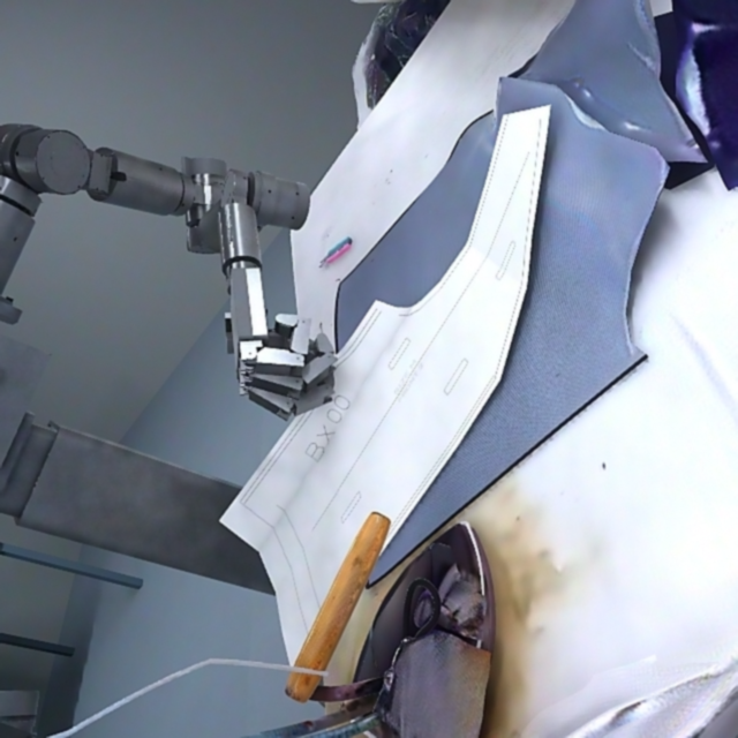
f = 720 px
Estimate depth: the black iron at (445,609). Use millimetres.
596
Tell me the distance between the camera and pixel (456,291). Use millimetres.
832
What's the depth to pixel (584,575)? Use millimetres.
554
From the viewpoint of this shot, is pixel (644,585) under 1000 millimetres away?
yes
